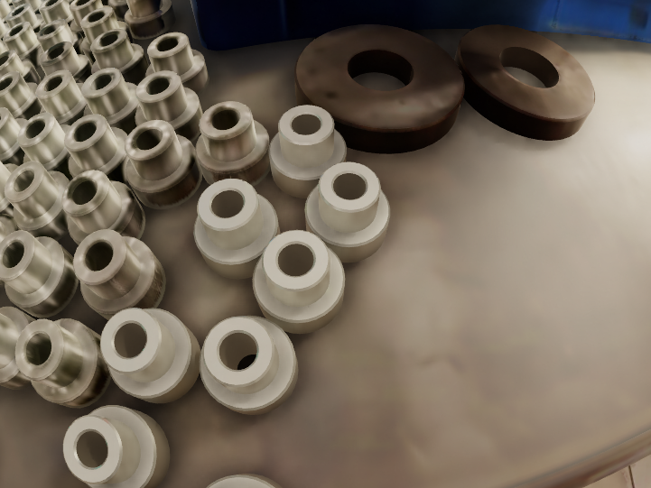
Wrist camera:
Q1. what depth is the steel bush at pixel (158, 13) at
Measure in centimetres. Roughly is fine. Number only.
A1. 21

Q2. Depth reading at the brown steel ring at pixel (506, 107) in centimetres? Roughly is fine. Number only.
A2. 17

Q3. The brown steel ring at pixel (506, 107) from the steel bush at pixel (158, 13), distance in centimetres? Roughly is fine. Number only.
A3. 19

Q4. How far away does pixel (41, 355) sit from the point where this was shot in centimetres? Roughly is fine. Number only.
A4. 12

